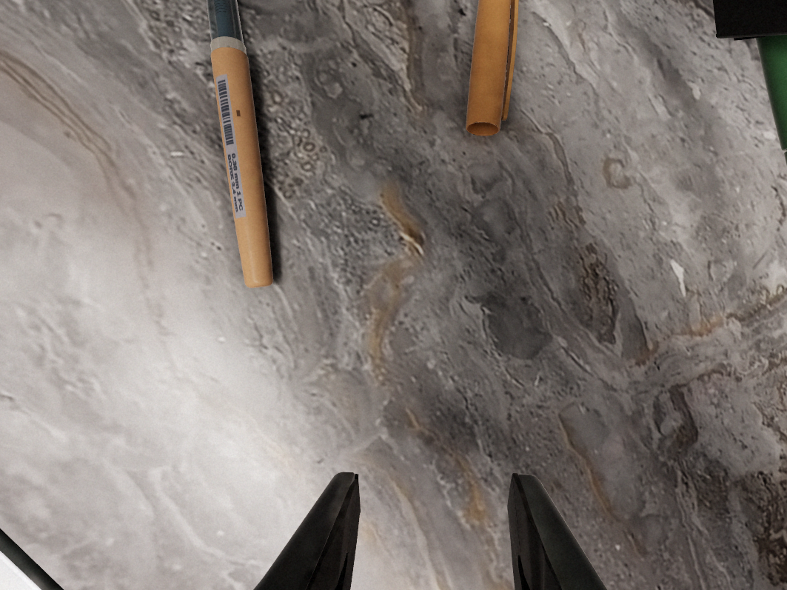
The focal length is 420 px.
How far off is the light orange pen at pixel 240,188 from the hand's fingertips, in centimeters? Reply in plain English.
It's 11.0 cm.
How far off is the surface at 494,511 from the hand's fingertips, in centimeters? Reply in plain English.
It's 7.8 cm.
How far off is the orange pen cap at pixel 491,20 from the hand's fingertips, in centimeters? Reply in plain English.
It's 15.8 cm.
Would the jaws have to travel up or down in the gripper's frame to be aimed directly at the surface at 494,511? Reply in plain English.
It's down.
